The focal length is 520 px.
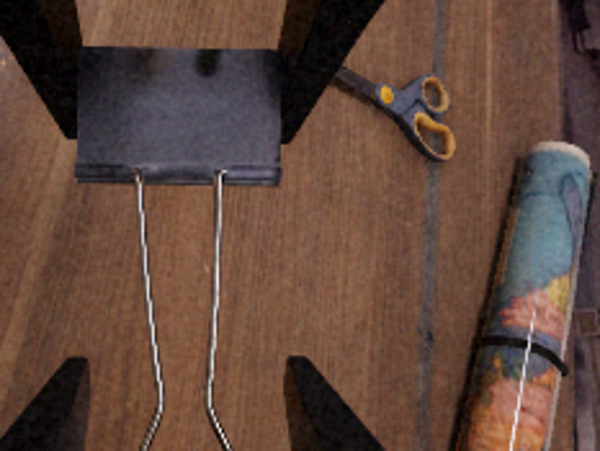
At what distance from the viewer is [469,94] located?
602 millimetres

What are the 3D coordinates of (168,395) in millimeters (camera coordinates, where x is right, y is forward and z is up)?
(-87, 317, -99)

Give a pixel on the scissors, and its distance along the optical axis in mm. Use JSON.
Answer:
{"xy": [390, 101], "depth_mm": 475}

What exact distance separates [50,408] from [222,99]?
0.249 feet

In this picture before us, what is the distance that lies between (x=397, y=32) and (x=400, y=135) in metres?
0.104

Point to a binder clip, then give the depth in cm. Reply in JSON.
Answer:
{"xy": [186, 99], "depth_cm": 12.0}

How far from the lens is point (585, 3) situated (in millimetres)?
775

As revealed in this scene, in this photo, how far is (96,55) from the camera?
0.370ft

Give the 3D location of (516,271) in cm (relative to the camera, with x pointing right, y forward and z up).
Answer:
(18.5, 56.3, -3.5)

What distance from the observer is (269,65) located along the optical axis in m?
0.123

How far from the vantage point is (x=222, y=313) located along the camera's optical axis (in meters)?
0.349

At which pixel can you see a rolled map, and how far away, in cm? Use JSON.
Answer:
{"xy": [521, 326], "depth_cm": 53.4}

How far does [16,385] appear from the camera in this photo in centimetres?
25.2

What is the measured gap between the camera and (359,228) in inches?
17.90

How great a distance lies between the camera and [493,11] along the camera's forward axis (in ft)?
2.162
